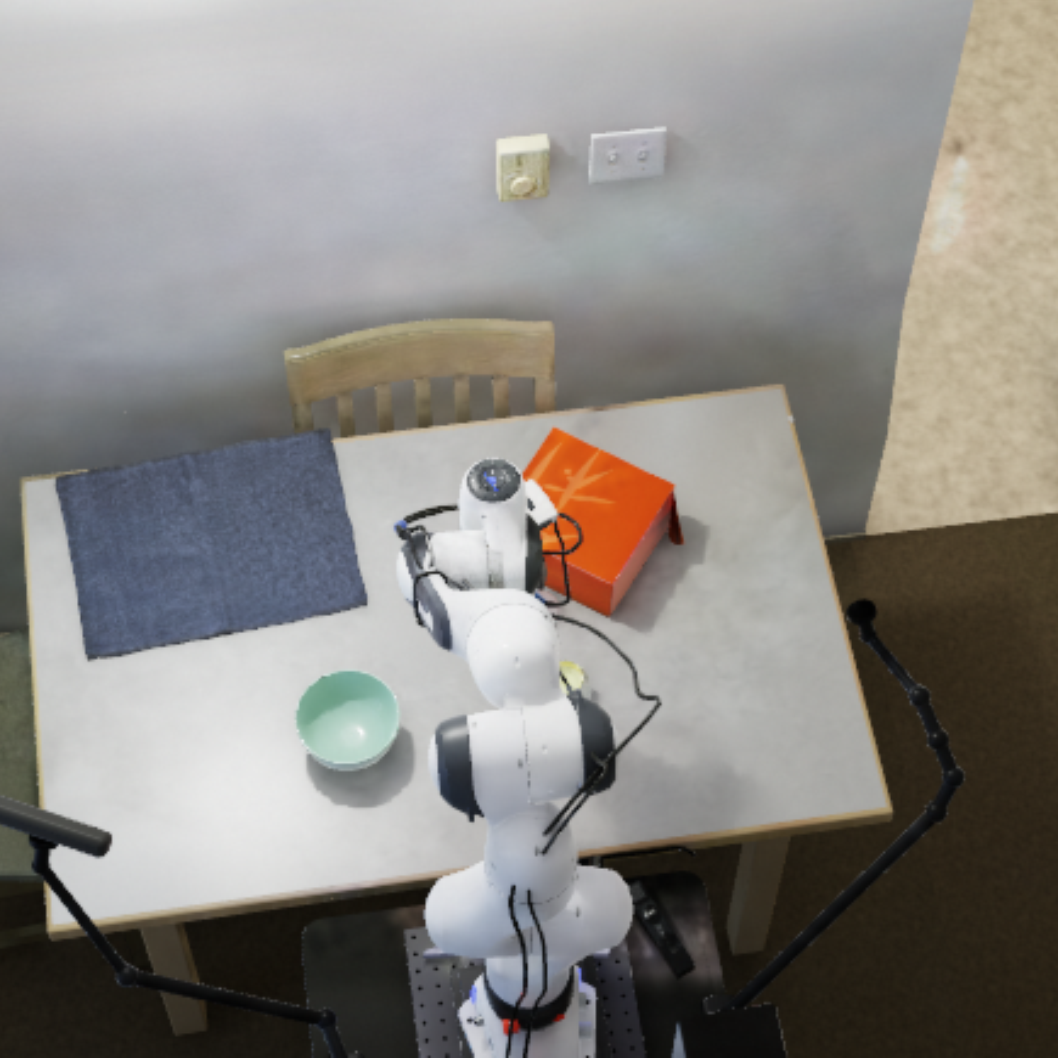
the dark blue placemat_width: 0.43 metres
the mint green bowl real width: 0.15 metres
distance from the wooden chair at [456, 341] to the mint green bowl at [329, 706]: 0.62 metres
depth at the mint green bowl: 3.66 metres
